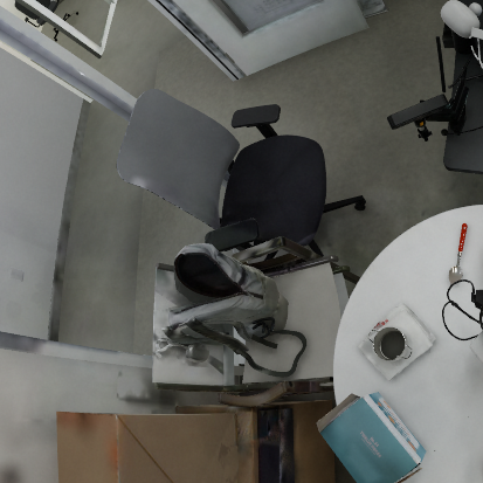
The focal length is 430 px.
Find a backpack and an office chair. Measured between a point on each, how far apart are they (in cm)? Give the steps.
Backpack: at (213, 284), depth: about 137.2 cm
Office chair: at (187, 156), depth: about 173.7 cm
Offset across the image: about 52.6 cm
Depth offset = 173.7 - 137.2 = 36.5 cm
Distance = sqrt(offset across the image^2 + depth offset^2) = sqrt(52.6^2 + 36.5^2) = 64.0 cm
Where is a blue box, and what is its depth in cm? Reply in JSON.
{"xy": [368, 421], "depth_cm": 98.7}
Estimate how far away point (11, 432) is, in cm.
107.8
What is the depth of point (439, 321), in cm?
112.2
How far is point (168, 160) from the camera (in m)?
1.67
